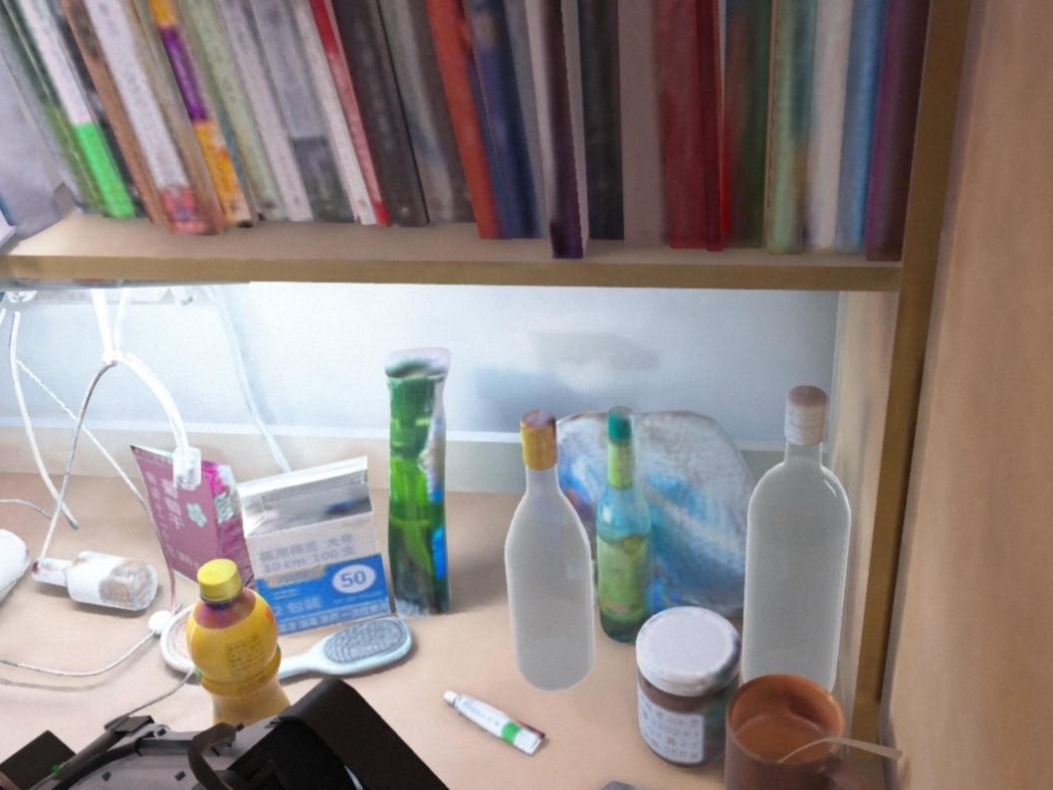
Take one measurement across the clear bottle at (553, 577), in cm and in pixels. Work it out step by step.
Real size: about 7.3 cm
Opposite edges: (506, 580), (592, 575)
Size in the image = sqrt((592 - 506)^2 + (580 - 575)^2) = 86 px
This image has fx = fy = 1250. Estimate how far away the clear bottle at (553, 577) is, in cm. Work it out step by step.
Distance = focal length * real size / size in the image = 1250 * 7.3 / 86 = 106.1 cm
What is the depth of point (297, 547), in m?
1.131
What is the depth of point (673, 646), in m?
1.002
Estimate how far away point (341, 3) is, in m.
0.785
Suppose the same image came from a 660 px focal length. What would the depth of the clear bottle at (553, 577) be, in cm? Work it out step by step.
Distance = focal length * real size / size in the image = 660 * 7.3 / 86 = 56.0 cm
